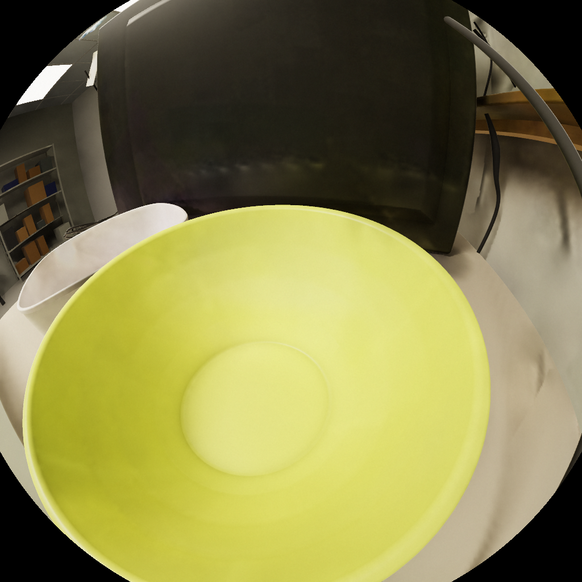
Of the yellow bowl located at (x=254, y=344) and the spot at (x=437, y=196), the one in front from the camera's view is the yellow bowl located at (x=254, y=344).
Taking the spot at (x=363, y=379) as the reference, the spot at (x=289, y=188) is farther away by 122 mm.
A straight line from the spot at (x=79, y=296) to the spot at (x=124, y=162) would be 292 mm long.
